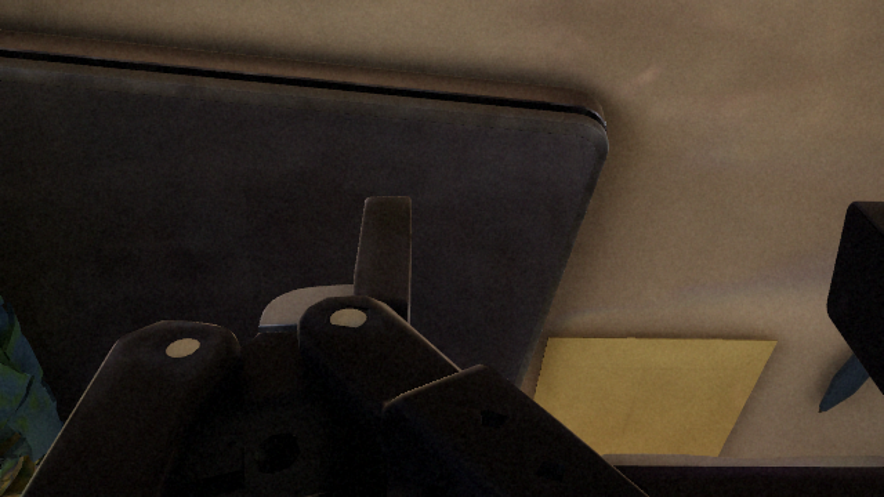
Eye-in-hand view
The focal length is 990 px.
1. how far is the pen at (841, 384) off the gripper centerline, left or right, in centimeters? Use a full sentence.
The off-center distance of the pen at (841, 384) from the gripper centerline is 11.1 centimeters right.
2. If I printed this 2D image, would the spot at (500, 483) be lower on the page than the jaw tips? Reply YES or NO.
YES.
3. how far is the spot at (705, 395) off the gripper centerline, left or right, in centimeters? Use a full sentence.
The off-center distance of the spot at (705, 395) from the gripper centerline is 6.6 centimeters right.
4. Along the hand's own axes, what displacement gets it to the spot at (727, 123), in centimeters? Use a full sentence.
In the end effector's own frame, reaching the spot at (727, 123) takes a move of 4.8 centimeters right, 1.4 centimeters down and 9.8 centimeters forward.
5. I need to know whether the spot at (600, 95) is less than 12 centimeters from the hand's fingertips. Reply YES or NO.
YES
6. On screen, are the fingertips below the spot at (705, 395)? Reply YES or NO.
NO.
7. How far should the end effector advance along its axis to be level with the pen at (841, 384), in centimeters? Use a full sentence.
Along the gripper's pointing direction, the pen at (841, 384) lies ahead of the fingertips by 13.3 centimeters.
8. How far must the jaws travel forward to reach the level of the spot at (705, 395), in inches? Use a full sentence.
Along the gripper's pointing direction, the spot at (705, 395) lies ahead of the fingertips by 5.5 inches.
